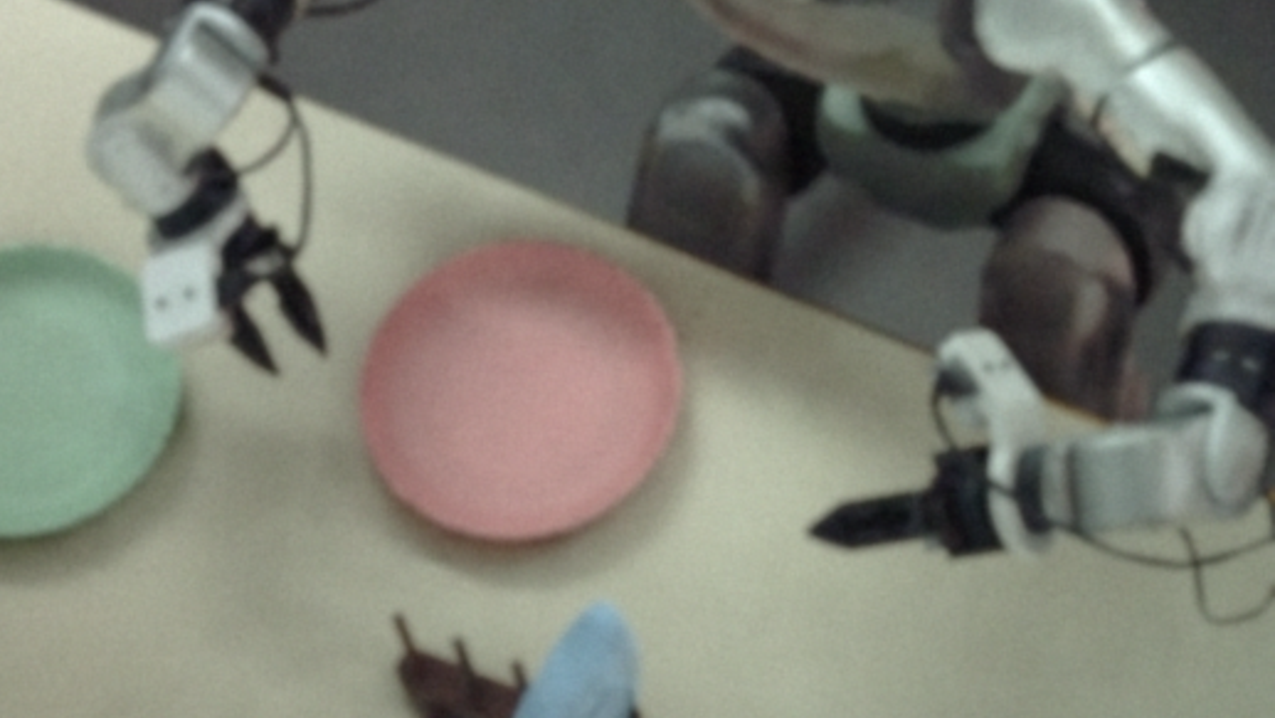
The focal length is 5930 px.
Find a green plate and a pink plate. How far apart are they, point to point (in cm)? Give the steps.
Green plate: at (30, 391), depth ≈ 360.0 cm
Pink plate: at (519, 440), depth ≈ 354.2 cm
Gap across the image ≈ 29.8 cm
Depth gap = 360.0 - 354.2 = 5.8 cm
Straight-line distance = sqrt(gap across the image^2 + depth gap^2) = sqrt(29.8^2 + 5.8^2) = 30.4 cm
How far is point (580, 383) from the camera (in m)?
3.552
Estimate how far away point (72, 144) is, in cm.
367.4
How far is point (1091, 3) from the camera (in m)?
3.266
